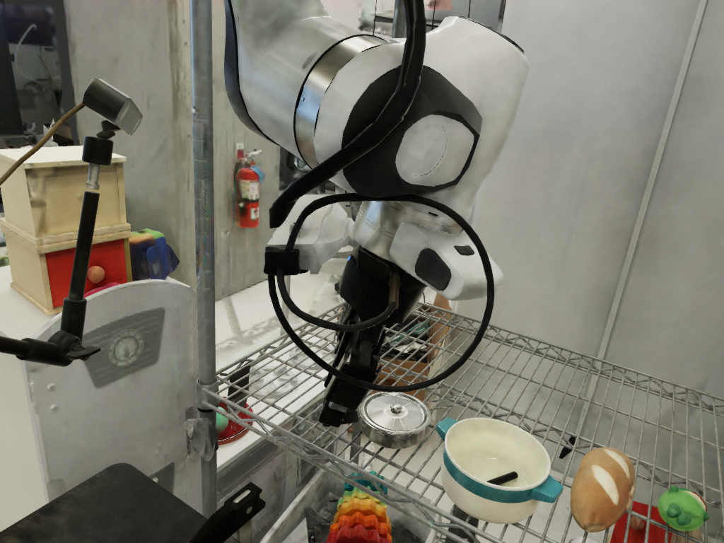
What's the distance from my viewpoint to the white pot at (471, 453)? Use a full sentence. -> The white pot at (471, 453) is at a depth of 68.8 centimeters.
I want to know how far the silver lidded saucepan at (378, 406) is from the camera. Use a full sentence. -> Seen from the camera, the silver lidded saucepan at (378, 406) lies at a depth of 72.7 centimeters.
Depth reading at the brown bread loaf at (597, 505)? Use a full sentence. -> The brown bread loaf at (597, 505) appears at a camera distance of 57.5 centimeters.
